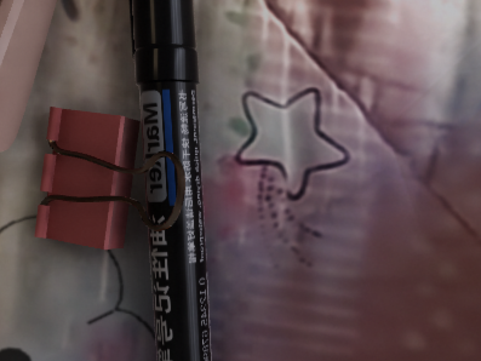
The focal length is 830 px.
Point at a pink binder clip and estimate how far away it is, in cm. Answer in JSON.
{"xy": [97, 201], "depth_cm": 20.1}
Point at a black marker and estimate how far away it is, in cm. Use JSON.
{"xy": [179, 327], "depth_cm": 20.1}
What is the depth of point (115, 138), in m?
0.200
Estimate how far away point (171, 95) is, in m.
0.196
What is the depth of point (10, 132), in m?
0.203
